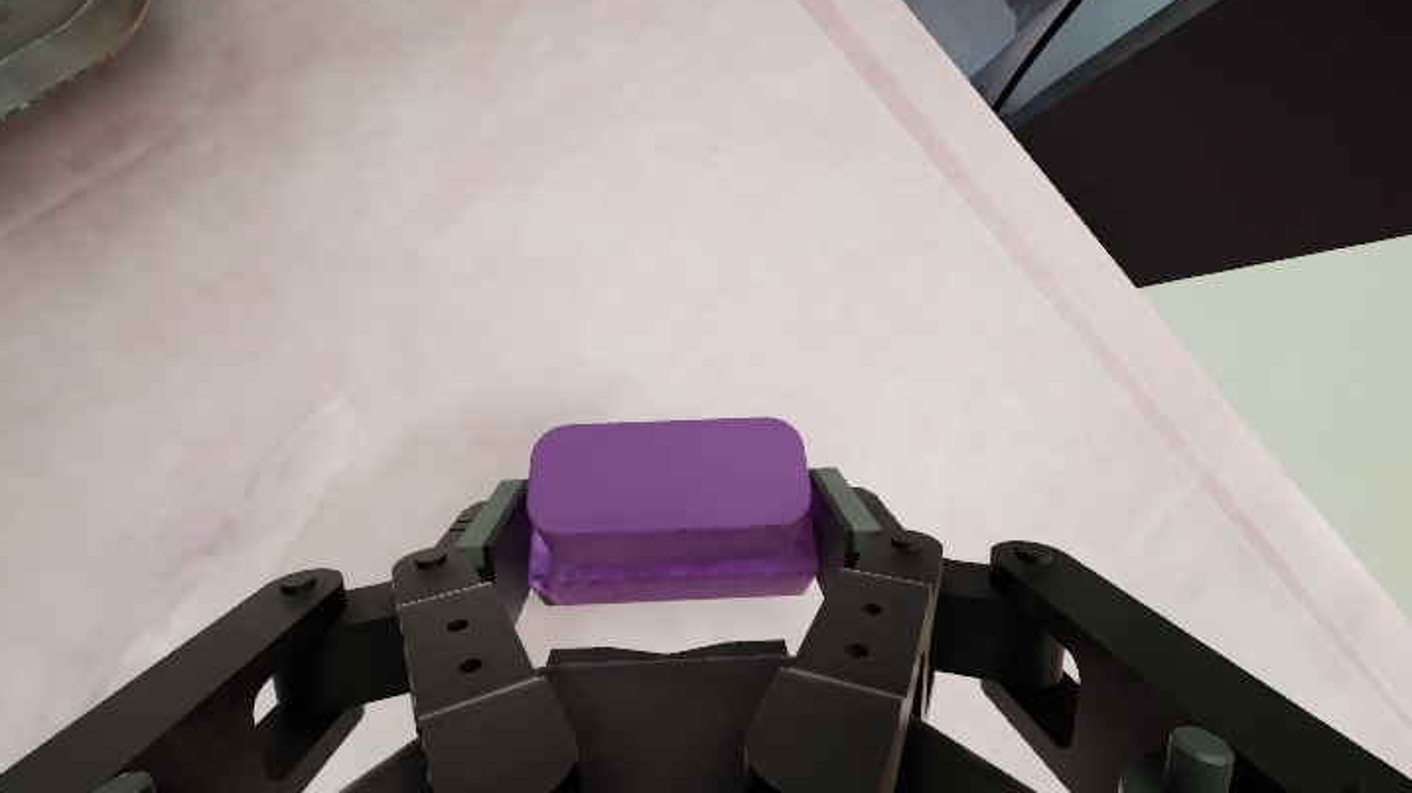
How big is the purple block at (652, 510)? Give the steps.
Physical size ≈ 5.4 cm
Edge pixels: (528, 516), (810, 504)
Size in pixels = √((810 - 528)² + (516 - 504)²) = 282 px
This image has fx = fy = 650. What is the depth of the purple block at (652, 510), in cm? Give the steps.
Depth = focal length × physical size / size in pixels = 650 × 5.4 / 282 = 12.4 cm
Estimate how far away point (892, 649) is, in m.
0.072
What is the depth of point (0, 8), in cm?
16.9
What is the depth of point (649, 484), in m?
0.128
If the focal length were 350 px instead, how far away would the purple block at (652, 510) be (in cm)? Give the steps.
Depth = focal length × physical size / size in pixels = 350 × 5.4 / 282 = 6.7 cm
